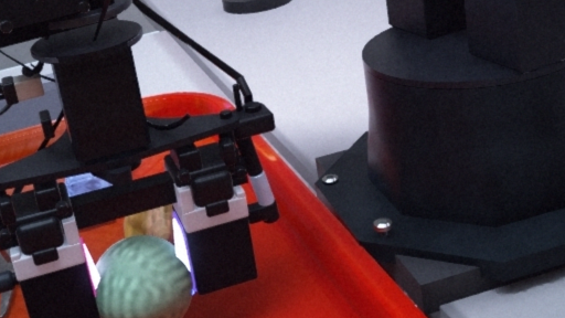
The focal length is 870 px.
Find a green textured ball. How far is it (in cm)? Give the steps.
Location: (152, 271)
Edges: (97, 287), (192, 287)
Size in the image = 192 − 97 = 95 px
True size ≈ 3.8 cm
Distance from the camera = focal length × true size ÷ size in the image = 870 × 3.8 ÷ 95 = 34.8 cm
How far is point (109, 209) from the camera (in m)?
0.339
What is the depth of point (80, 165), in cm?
32.5
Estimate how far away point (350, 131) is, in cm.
53.0
